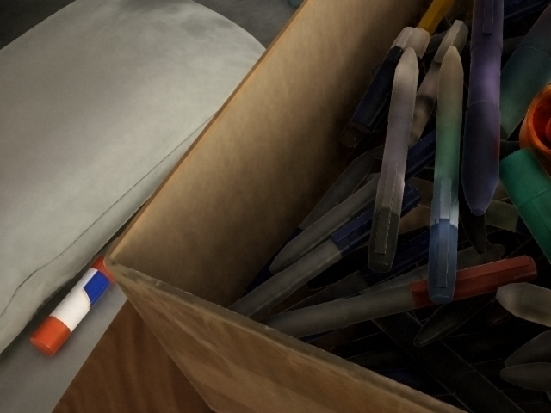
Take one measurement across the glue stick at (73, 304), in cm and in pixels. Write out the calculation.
Real size ≈ 2.6 cm
Edges: (64, 297), (85, 314)
Size in pixels = √((85 - 64)² + (314 - 297)²) = 27 px
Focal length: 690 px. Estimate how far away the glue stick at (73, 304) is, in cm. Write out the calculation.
Distance from the camera = focal length × real size / size in pixels = 690 × 2.6 / 27 = 66.4 cm
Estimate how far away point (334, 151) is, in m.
0.268
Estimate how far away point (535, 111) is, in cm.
22.0
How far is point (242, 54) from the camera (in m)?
0.780
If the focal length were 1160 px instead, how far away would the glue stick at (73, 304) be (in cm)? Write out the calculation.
Distance from the camera = focal length × real size / size in pixels = 1160 × 2.6 / 27 = 111.7 cm
